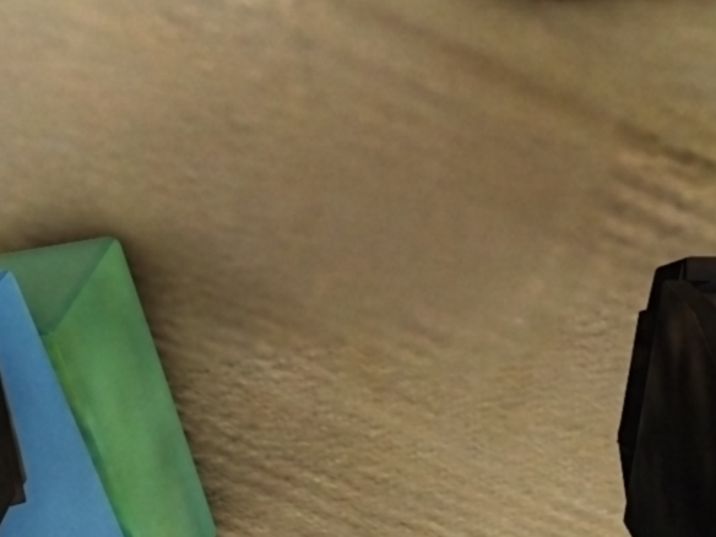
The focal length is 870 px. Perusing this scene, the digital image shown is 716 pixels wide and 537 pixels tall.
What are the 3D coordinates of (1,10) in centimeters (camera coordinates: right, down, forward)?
(-4.7, -3.4, 11.6)

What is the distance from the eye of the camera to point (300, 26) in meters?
0.116

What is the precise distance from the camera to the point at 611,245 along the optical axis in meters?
0.129

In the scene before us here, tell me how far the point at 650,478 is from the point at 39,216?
96mm

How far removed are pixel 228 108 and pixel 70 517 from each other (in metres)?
0.057

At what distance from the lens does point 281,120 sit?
4.79 inches

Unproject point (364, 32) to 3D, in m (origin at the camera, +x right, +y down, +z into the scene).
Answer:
(0.001, -0.031, 0.116)

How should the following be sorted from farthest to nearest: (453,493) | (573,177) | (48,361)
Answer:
(453,493) → (573,177) → (48,361)

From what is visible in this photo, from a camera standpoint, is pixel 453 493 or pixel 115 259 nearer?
pixel 115 259

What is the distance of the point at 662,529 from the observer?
62 millimetres

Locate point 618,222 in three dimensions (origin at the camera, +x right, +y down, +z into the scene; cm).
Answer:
(3.8, -0.7, 12.8)

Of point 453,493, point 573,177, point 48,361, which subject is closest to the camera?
point 48,361

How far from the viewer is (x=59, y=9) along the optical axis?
11.6 cm

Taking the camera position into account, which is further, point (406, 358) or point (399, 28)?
point (406, 358)

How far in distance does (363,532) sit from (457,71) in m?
0.082

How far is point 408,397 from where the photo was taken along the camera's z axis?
0.463 feet

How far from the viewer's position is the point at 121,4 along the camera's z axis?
0.115m

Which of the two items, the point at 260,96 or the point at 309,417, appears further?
the point at 309,417

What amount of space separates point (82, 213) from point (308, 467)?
56 mm

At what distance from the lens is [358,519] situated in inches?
5.99

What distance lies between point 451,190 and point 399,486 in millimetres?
54

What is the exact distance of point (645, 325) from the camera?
0.219 feet
